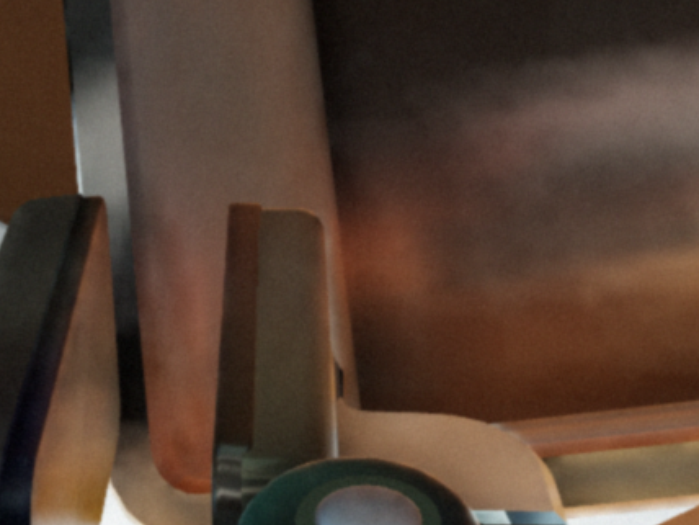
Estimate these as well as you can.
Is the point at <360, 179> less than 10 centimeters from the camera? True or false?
false
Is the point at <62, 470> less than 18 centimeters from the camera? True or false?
true
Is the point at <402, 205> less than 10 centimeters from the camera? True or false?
false
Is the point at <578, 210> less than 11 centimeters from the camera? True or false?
false
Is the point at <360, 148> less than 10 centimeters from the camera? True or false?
false
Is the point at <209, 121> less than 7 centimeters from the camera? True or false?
false
